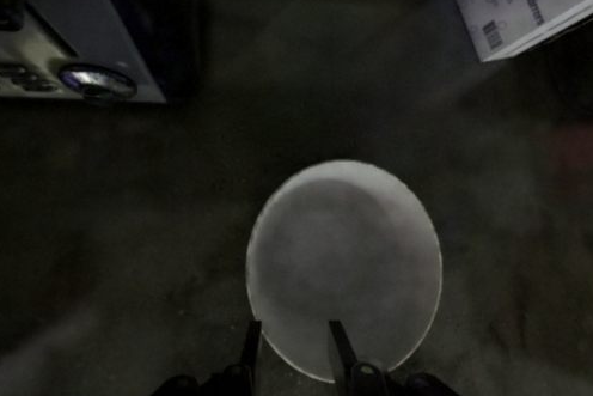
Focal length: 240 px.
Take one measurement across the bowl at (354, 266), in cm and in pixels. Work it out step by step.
Physical size ≈ 17.1 cm
Edge pixels: (247, 287), (439, 250)
Apparent size = √((439 − 247)² + (287 − 250)²) = 196 px
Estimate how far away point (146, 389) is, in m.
0.206
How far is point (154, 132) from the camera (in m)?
0.241
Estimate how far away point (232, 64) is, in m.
0.271
